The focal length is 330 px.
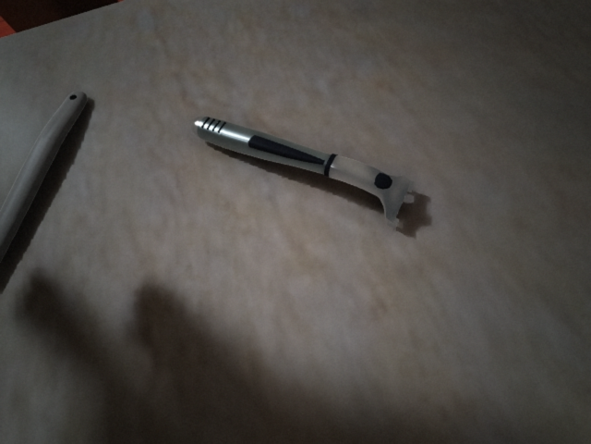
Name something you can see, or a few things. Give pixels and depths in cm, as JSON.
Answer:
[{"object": "long off-white bar", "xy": [55, 130], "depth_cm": 18.7}, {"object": "silver razor handle", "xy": [367, 180], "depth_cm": 14.0}]

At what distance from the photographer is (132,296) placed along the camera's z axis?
0.494 feet

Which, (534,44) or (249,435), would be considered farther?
(534,44)

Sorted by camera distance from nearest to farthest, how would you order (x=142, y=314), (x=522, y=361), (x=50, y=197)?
(x=522, y=361) < (x=142, y=314) < (x=50, y=197)

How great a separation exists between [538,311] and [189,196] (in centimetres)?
16.2

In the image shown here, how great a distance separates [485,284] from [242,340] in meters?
0.10

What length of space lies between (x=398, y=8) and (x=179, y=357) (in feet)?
0.76

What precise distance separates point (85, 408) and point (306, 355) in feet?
0.30

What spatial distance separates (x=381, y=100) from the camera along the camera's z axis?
18.0 cm

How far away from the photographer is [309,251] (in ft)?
0.49

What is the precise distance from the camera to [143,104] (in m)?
0.20

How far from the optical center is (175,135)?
0.19 m

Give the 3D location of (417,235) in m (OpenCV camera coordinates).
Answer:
(0.054, 0.006, 0.147)

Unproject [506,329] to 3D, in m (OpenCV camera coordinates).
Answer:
(0.081, 0.042, 0.127)

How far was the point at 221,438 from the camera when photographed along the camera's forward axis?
0.12 metres

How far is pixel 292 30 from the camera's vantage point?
0.691 ft

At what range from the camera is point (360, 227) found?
15.1 cm

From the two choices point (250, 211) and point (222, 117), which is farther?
point (222, 117)
